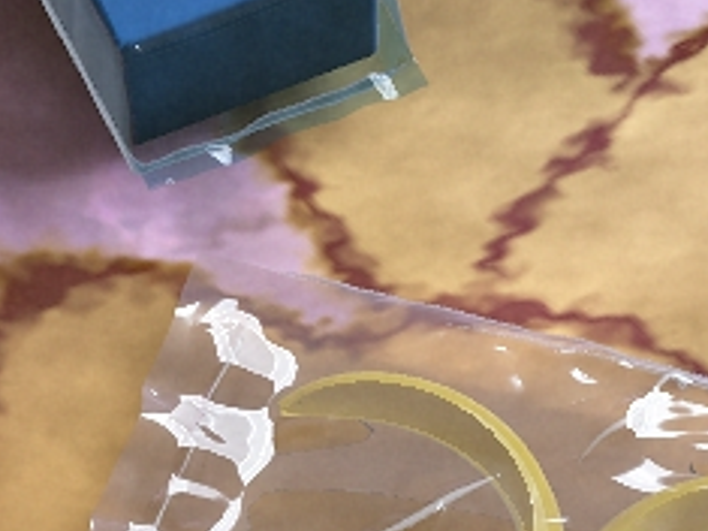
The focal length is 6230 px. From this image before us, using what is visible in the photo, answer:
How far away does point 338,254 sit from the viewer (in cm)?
63.3

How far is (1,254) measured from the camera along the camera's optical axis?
633mm

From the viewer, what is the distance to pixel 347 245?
2.078 feet

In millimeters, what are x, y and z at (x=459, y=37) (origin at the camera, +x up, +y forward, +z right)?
(24, 652, 11)

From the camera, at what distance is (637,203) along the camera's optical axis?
63.5cm

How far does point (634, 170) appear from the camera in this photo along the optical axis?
638mm

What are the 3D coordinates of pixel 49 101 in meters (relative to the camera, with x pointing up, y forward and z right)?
(0.017, 0.643, -0.031)

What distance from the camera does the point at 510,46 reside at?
65.1 cm

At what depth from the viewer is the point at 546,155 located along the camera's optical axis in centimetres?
63.9

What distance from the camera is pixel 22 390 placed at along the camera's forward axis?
2.047 feet

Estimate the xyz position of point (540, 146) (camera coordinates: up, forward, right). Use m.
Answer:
(0.012, 0.641, 0.019)

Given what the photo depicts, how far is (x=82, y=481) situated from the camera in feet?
2.027
